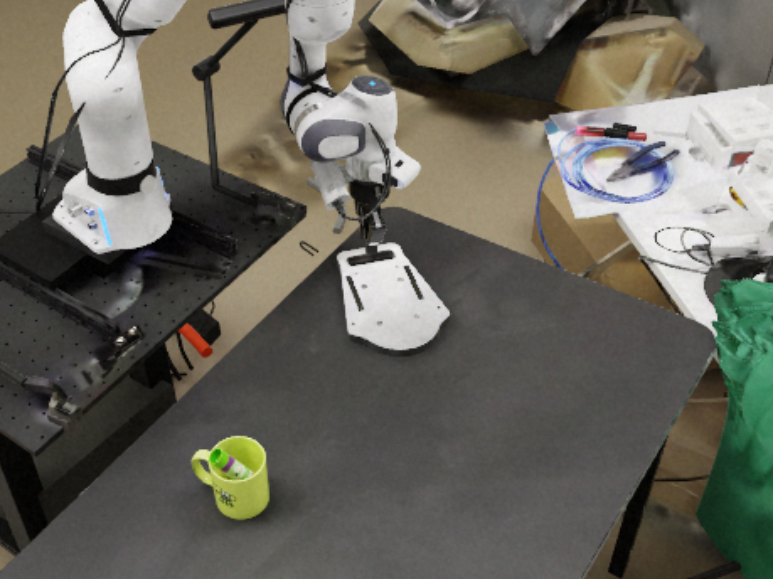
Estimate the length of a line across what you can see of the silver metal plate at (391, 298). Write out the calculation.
Actual size ≈ 16.5 cm
Opposite edges: (345, 307), (434, 294)
Size in the image = √((434 - 345)² + (307 - 294)²) = 90 px
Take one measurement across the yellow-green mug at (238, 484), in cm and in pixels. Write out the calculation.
Actual size ≈ 12.3 cm
Opposite edges: (220, 441), (252, 516)
Size in the image = √((252 - 220)² + (516 - 441)²) = 82 px
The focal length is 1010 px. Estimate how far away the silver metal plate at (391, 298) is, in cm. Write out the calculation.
Distance from the camera = focal length · actual size / size in the image = 1010 · 16.5 / 90 = 185.2 cm
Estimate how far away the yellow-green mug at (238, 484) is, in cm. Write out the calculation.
Distance from the camera = focal length · actual size / size in the image = 1010 · 12.3 / 82 = 151.5 cm
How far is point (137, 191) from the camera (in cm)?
167.9
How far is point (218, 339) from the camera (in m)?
2.804
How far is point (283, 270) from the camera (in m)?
3.004
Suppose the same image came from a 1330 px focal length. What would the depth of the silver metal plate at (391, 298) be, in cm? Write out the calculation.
Distance from the camera = focal length · actual size / size in the image = 1330 · 16.5 / 90 = 243.8 cm
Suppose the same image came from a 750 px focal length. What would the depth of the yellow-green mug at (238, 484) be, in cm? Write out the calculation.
Distance from the camera = focal length · actual size / size in the image = 750 · 12.3 / 82 = 112.5 cm
